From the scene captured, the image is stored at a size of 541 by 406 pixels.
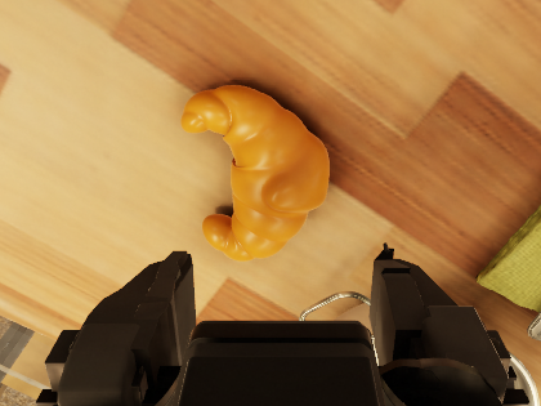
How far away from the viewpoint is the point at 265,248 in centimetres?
19.6

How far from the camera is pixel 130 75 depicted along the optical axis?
18.9 cm

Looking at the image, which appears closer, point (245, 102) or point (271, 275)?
point (245, 102)

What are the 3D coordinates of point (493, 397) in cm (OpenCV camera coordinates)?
(4.1, 3.5, 9.7)

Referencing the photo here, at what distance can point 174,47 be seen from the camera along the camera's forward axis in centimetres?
18.4

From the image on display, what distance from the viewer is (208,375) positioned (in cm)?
7.0

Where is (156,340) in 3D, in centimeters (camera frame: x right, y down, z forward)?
(-2.4, 2.9, 11.4)

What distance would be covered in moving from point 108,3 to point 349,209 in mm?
111

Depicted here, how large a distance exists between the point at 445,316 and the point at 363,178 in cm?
9.5

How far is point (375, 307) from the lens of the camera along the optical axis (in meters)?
0.14

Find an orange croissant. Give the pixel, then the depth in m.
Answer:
(267, 156), 0.178 m

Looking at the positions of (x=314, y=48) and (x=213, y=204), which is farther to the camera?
(x=213, y=204)

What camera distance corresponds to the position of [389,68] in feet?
0.60

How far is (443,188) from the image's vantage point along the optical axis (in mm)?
201

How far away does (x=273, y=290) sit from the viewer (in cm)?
22.7

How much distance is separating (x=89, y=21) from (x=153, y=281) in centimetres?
9.7

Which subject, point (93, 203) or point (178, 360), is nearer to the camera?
point (178, 360)
